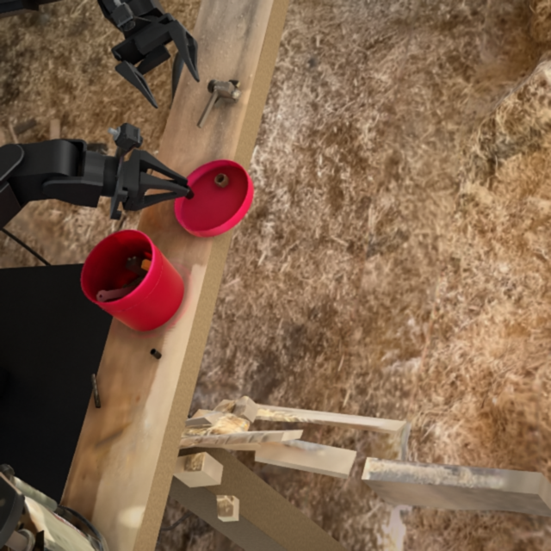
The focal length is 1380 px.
checking depth order, the spot at (75,401) or the red plastic lid at (216,208) nearer the camera?
Options: the red plastic lid at (216,208) | the spot at (75,401)
the red plastic lid at (216,208)
Is the gap between the camera and the spot at (63,463) smaller than 1 meter?
Options: Yes | No
No
Find the depth of the spot at (130,11).
Options: 0.49 meters | 0.98 meters | 1.94 meters
1.94 meters
What's the straight distance from the red plastic lid at (216,208) over to the spot at (43,362)?
Options: 1.29 meters | 0.75 meters
0.75 meters
I'm wondering how far the spot at (211,89) is from the spot at (93,383).
Options: 0.48 meters | 0.31 meters
0.48 meters
Camera distance of the spot at (211,89)?
Options: 4.10 meters | 8.23 meters | 1.02 meters | 2.05 meters
2.05 meters
Could you estimate how far the spot at (93,383) is from the camera?
Options: 1.17 meters | 1.89 meters | 0.73 meters | 3.04 meters
1.89 meters
distance from camera to the spot at (83,269)?
Options: 1.88 meters | 3.92 meters
1.88 meters
